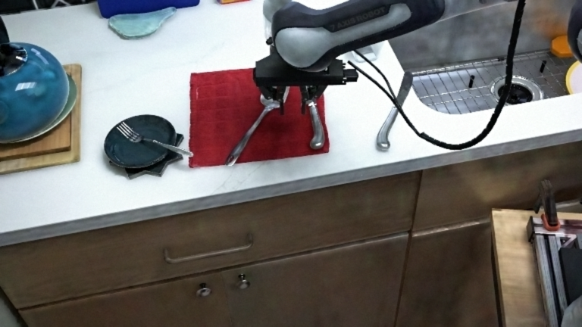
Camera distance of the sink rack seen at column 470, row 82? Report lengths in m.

1.63 meters

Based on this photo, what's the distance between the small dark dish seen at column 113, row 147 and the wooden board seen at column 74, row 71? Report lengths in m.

0.26 meters

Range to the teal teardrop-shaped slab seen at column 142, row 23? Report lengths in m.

1.44 meters

